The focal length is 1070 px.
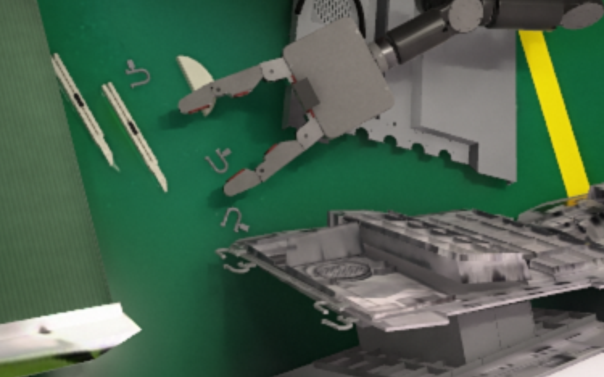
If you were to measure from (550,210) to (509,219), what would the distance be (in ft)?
0.642

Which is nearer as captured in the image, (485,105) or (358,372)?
(358,372)

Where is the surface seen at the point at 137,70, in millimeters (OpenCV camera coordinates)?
(-230, -166, 1513)

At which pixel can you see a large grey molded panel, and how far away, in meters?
(374, 260), 1.396 meters

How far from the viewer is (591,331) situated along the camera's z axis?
136.9 cm

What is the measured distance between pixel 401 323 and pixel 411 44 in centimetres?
46.7

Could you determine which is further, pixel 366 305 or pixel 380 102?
pixel 380 102

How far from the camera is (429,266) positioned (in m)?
1.295

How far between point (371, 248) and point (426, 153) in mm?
268

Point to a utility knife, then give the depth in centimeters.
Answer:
(60, 66), 146.2 centimeters

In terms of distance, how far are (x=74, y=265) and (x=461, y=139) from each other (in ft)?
2.233

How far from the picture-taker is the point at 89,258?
4.310 feet

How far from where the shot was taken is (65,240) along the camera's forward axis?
1.298 meters

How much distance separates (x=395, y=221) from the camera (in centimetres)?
143.2

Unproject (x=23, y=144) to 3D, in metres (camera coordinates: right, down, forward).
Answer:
(-0.332, -0.053, 1.300)

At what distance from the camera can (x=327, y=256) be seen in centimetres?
138.5

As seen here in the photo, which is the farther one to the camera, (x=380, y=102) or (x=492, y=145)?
(x=492, y=145)

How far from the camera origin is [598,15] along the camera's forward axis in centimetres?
164.6

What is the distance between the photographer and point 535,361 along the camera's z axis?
4.221ft
